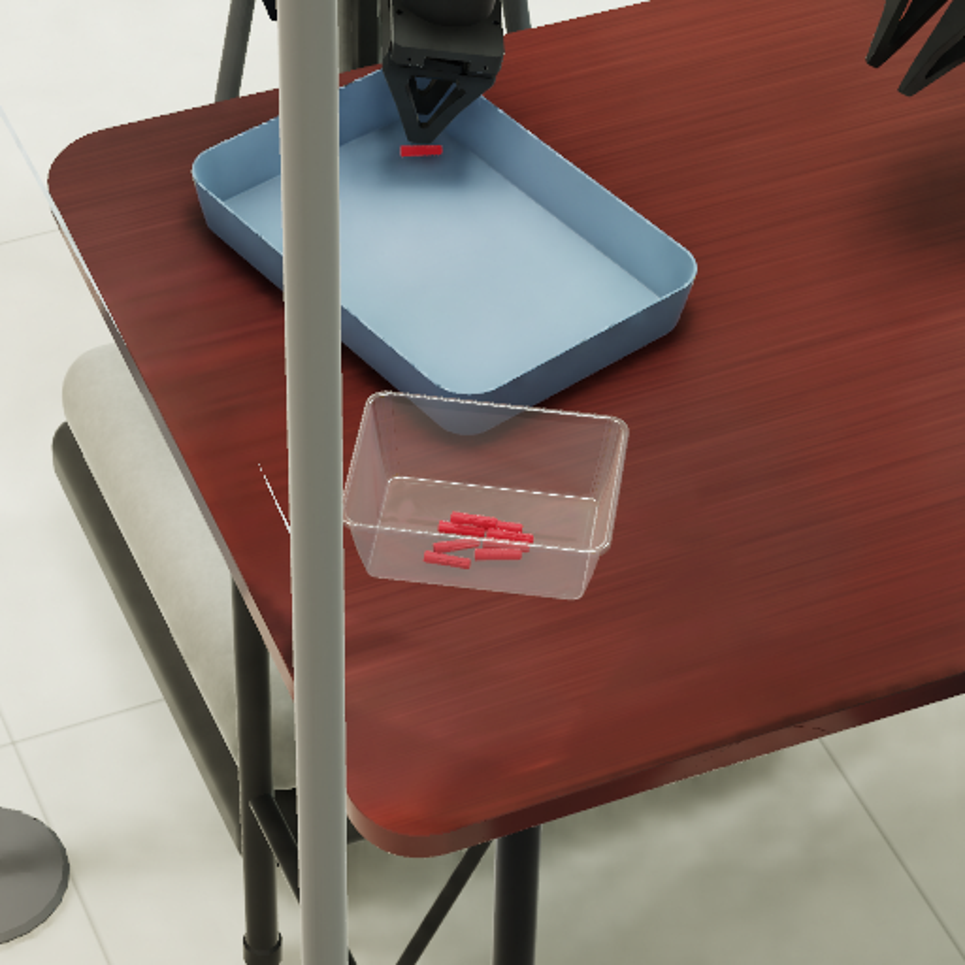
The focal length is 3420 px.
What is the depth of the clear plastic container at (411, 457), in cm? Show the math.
Real size ≈ 14.4 cm
Edge pixels: (347, 479), (616, 510)
Size in the image = √((616 − 347)² + (510 − 479)²) = 271 px
Depth = focal length × real size ÷ size in the image = 3420 × 14.4 ÷ 271 = 181.7 cm
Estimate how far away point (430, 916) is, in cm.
224.4
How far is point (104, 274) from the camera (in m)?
2.003
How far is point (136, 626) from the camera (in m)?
2.694
